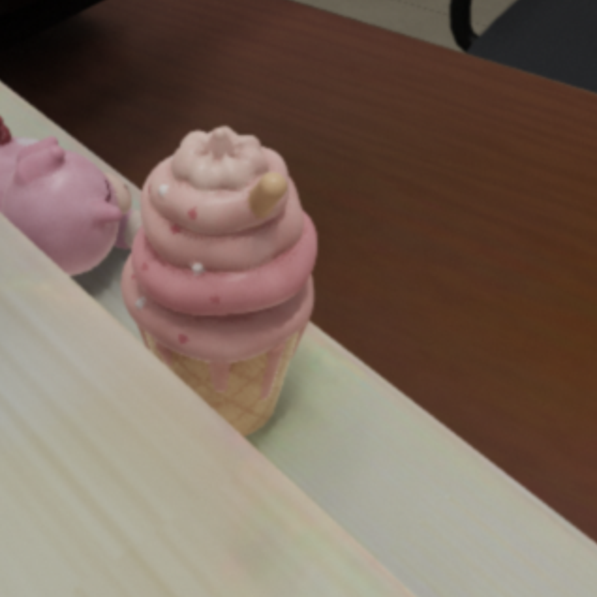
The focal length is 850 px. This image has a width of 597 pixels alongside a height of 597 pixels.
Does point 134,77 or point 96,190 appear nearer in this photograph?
point 96,190

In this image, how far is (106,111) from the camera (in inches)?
14.80

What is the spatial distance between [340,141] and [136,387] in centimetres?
26.9

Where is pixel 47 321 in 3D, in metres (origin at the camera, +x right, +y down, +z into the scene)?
(-0.036, 0.003, 0.123)

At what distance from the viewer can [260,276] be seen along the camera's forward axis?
0.148m

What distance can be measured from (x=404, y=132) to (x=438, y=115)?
23 mm

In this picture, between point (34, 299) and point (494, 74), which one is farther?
point (494, 74)

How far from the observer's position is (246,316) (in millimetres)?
158

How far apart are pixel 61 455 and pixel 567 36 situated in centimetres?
108.7

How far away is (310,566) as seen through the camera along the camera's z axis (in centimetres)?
9.6

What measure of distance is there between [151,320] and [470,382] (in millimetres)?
139

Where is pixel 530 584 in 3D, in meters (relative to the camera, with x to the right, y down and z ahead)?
(0.044, 0.055, 0.162)

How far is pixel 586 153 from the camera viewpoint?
0.373 m

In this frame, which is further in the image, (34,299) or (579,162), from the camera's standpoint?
(579,162)

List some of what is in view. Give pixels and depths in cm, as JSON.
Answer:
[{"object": "tall pink toy", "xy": [252, 261], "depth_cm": 14.7}]

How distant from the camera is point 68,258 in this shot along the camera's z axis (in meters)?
0.200

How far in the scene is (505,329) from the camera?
0.941 ft

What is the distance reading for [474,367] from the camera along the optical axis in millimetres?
273
